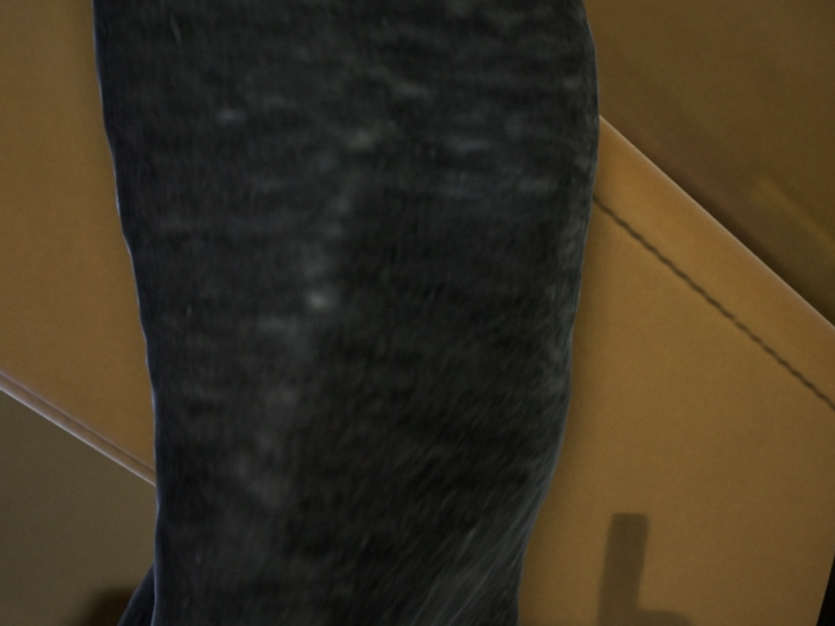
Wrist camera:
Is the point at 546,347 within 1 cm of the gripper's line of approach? nope
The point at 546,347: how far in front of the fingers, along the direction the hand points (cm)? around 3.0 cm
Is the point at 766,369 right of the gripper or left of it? right
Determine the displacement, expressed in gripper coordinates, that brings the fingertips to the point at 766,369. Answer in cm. right 6.6 cm, down 1.0 cm and forward 5.0 cm
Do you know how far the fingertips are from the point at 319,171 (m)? around 0.036 m
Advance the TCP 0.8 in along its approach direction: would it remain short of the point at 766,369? yep
